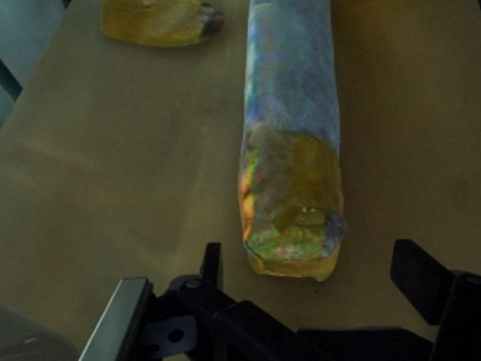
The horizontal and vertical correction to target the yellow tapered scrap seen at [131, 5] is 14 cm to the left and 16 cm up.
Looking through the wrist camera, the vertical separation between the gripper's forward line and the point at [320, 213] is 1 cm up.
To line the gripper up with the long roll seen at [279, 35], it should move 0 cm to the left and 12 cm up.
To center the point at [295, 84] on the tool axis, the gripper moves 1 cm to the right and 8 cm up.
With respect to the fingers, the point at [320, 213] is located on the right.
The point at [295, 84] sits 13 cm from the gripper's fingertips.
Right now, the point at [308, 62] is 15 cm from the gripper tips.
